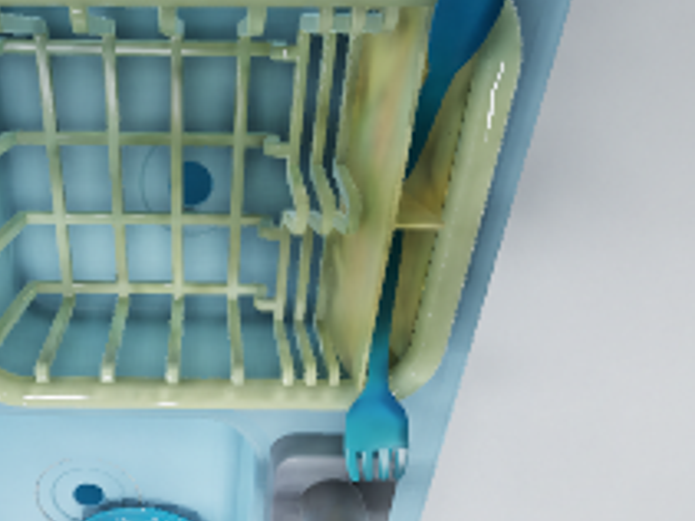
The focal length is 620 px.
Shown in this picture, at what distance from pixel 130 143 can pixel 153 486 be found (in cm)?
18.2

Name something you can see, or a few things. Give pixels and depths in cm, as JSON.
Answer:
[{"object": "blue toy fork", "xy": [387, 417], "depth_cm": 23.2}]

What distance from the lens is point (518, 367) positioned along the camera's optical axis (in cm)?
37.6

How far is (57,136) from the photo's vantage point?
236mm

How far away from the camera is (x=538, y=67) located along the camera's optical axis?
0.707 ft

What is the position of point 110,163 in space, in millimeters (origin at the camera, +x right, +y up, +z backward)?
(-95, 38, -244)

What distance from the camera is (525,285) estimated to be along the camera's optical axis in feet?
1.172

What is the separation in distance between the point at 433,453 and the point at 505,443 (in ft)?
0.485

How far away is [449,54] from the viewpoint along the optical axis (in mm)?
202

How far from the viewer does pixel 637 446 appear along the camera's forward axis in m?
0.414

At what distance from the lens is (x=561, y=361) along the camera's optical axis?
14.94 inches

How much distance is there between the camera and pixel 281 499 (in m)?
0.238

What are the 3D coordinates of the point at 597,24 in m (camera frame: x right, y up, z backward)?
(0.095, 0.090, -0.318)
